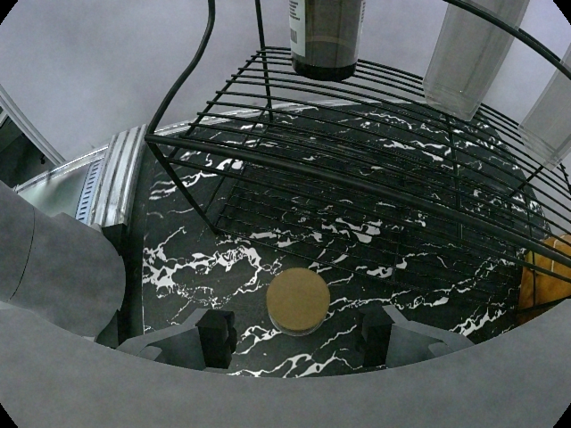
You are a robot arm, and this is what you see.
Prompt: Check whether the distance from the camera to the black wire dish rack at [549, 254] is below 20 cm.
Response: Yes

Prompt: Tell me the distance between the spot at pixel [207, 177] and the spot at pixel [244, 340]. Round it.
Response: ~22 cm

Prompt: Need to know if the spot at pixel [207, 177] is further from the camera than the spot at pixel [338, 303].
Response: Yes

